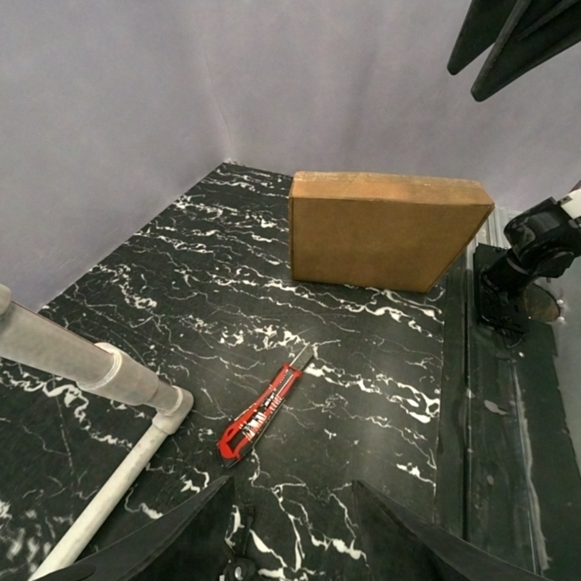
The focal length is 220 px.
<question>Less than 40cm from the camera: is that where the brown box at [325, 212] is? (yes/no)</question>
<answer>Yes.</answer>
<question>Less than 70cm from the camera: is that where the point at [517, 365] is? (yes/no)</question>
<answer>Yes.</answer>
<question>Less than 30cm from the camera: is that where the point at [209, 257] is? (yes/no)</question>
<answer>No.</answer>
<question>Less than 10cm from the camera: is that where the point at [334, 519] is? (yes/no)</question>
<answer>No.</answer>
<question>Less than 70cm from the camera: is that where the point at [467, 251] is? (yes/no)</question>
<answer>Yes.</answer>
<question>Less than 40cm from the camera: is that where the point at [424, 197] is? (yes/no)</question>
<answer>Yes.</answer>
